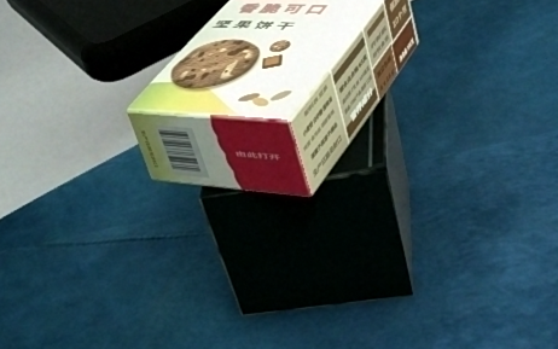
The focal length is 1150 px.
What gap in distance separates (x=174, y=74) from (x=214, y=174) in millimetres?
61

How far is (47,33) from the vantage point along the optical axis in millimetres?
1720

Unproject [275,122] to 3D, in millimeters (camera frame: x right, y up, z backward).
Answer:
(-1, 25, -560)

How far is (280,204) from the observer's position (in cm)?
60.7

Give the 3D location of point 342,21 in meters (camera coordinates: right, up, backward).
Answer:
(0.034, 0.083, -0.623)

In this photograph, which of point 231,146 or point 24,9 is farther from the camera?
point 24,9

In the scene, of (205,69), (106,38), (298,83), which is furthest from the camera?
(106,38)

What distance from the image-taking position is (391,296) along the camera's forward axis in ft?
2.09

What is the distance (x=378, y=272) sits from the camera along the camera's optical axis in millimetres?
628

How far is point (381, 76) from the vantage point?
638mm

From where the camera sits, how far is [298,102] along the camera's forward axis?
56.6 centimetres

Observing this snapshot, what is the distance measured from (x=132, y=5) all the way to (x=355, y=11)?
3.521 feet

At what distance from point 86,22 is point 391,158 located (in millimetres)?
1104

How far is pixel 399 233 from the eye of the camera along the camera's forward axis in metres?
0.61

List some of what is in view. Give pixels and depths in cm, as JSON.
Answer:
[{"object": "black box", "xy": [370, 254], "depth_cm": 62.1}, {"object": "cookie box", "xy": [312, 94], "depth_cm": 57.2}]

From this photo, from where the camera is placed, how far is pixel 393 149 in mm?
638

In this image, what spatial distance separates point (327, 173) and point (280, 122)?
0.163 feet

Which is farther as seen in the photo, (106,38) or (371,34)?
(106,38)
